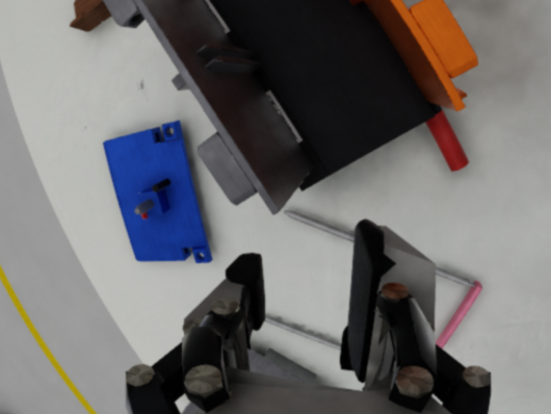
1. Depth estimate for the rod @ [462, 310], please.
~10.1 in
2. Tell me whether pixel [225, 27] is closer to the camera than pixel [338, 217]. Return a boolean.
True
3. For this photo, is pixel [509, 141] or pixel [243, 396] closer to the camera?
Pixel [243, 396]
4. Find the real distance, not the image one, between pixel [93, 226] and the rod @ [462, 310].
~14.2 in
